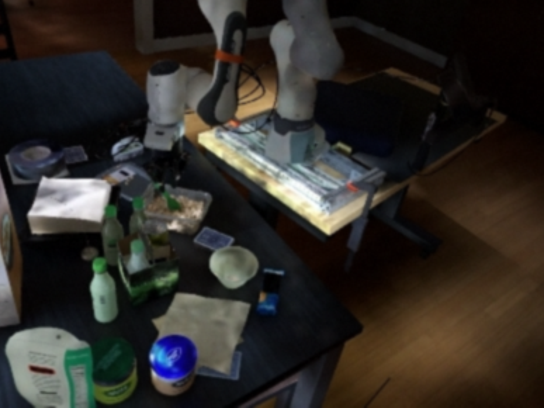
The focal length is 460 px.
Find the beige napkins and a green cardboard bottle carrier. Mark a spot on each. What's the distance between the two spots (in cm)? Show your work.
Beige napkins: pixel (224, 331), depth ≈ 100.3 cm
Green cardboard bottle carrier: pixel (155, 282), depth ≈ 102.8 cm
Gap across the image ≈ 18.6 cm
Depth gap = 102.8 - 100.3 = 2.5 cm
Straight-line distance = √(gap across the image² + depth gap²) = √(18.6² + 2.5²) = 18.8 cm
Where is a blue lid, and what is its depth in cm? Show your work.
Location: (176, 365)
Edge pixels: (149, 356), (196, 356)
Size in the image = 196 - 149 = 47 px
Actual size ≈ 8.9 cm
Distance = focal length · actual size / size in the image = 460 · 8.9 / 47 = 87.1 cm
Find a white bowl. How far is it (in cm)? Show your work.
Location: (249, 265)
Edge pixels: (218, 249), (248, 279)
Size in the image = √((248 - 218)² + (279 - 249)²) = 42 px
Actual size ≈ 10.4 cm
Distance = focal length · actual size / size in the image = 460 · 10.4 / 42 = 113.9 cm
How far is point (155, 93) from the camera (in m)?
1.05
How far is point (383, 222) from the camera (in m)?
2.55
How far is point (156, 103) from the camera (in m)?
1.06
